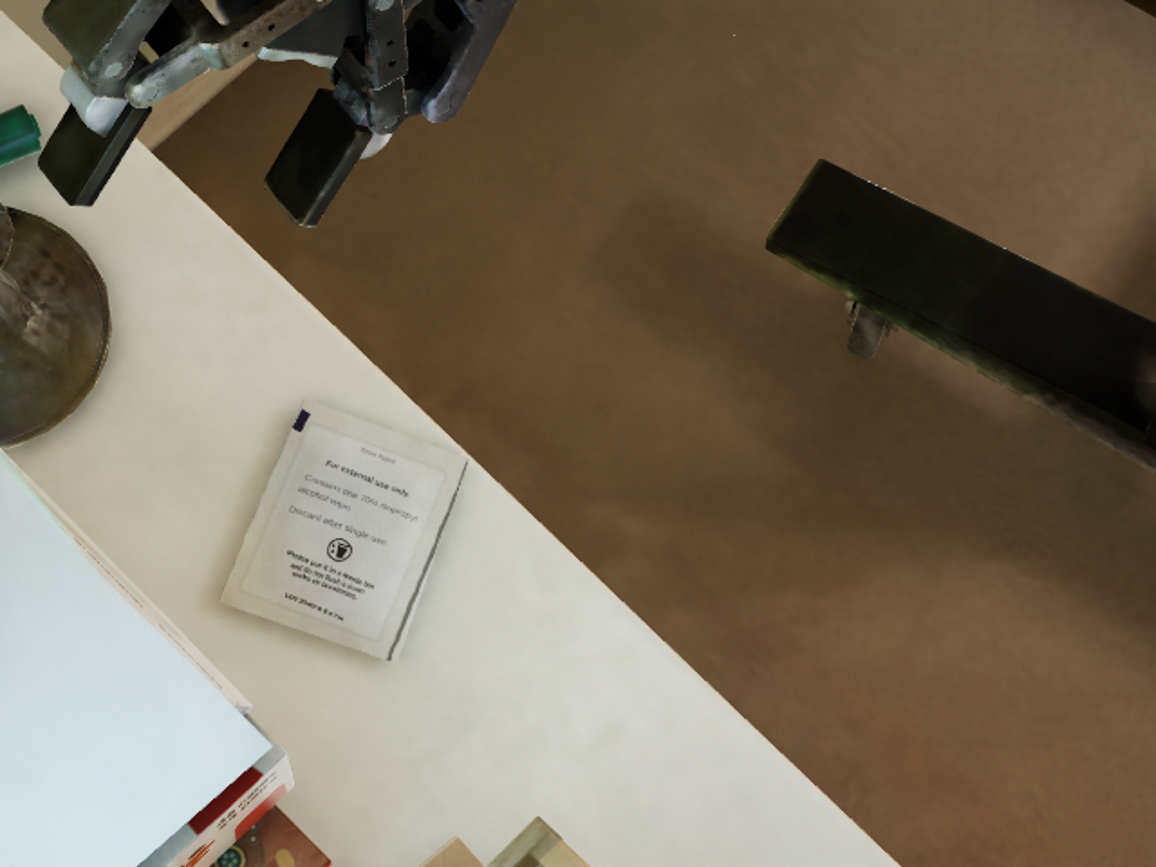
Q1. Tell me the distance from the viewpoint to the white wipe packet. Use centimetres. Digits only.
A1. 133

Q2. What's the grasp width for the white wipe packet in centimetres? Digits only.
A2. 7

